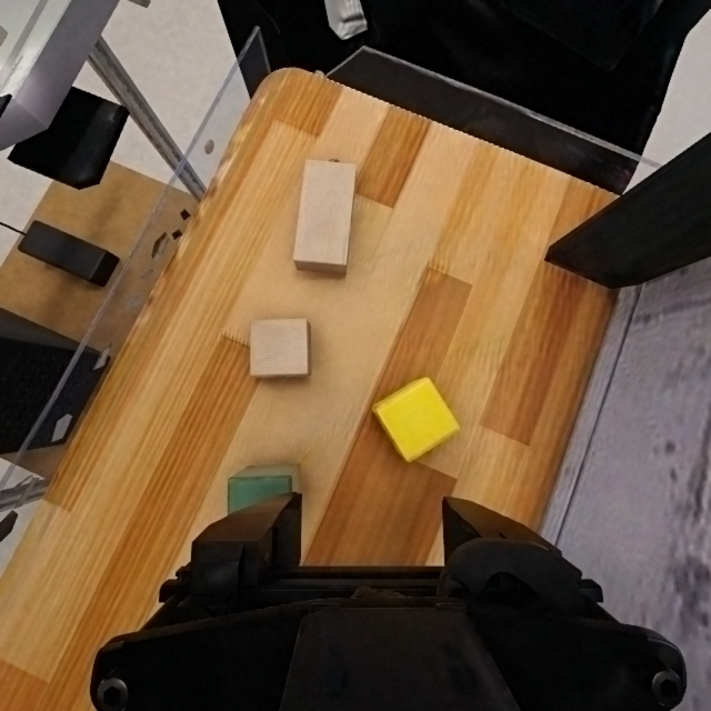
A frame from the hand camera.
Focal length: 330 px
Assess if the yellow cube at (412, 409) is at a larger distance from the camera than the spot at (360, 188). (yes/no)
No

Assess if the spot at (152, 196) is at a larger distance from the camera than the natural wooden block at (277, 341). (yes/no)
Yes

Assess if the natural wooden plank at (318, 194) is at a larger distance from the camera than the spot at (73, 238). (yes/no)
No

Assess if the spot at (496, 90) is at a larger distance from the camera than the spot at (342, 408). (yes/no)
Yes

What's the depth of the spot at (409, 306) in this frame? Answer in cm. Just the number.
19.1

